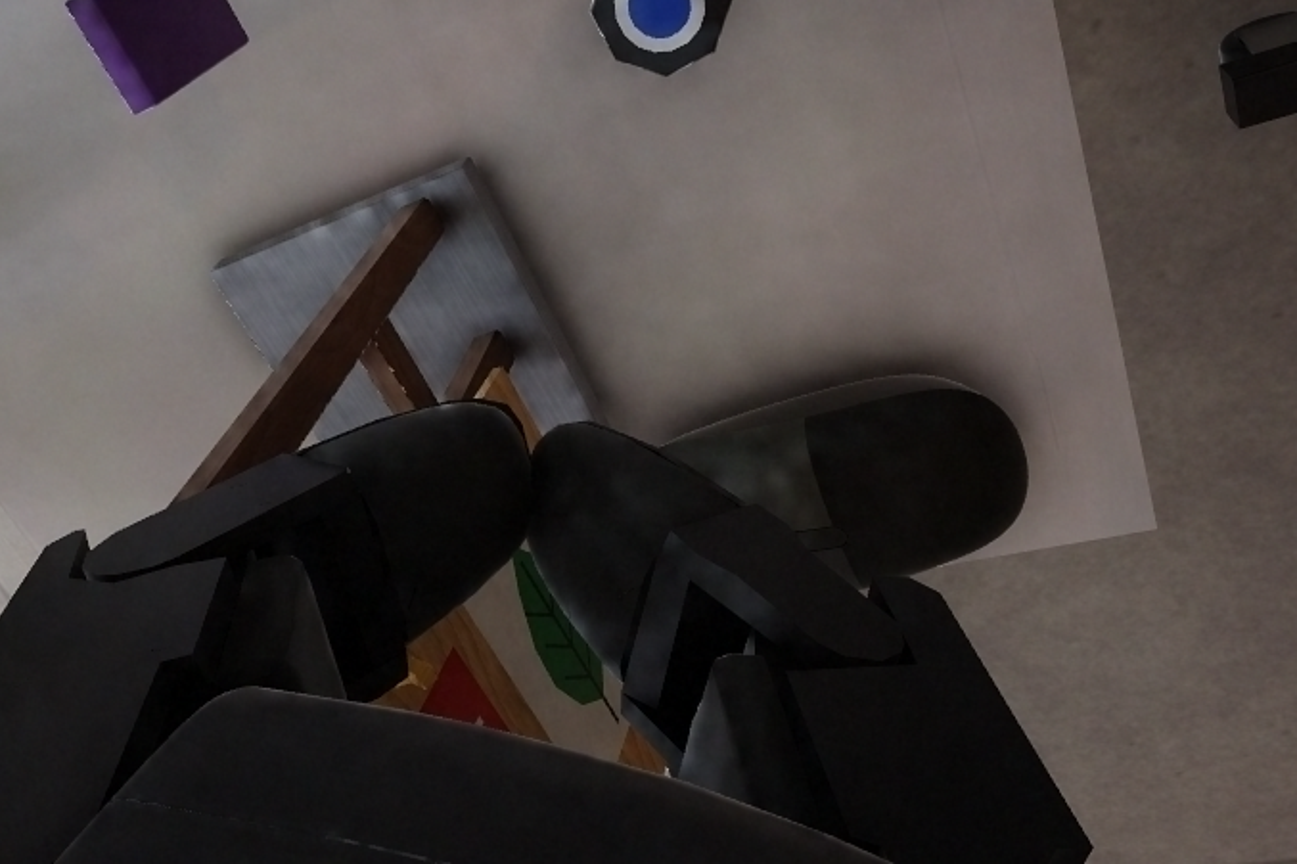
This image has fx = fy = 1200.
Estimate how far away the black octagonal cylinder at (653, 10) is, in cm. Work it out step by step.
Actual span ≈ 3.1 cm
Opposite edges: (590, 10), (729, 10)
Span in pixels = 729 - 590 = 139 px
Depth = focal length * actual span / span in pixels = 1200 * 3.1 / 139 = 26.8 cm
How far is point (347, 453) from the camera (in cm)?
13.5
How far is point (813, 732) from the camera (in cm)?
10.4
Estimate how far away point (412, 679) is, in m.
0.238
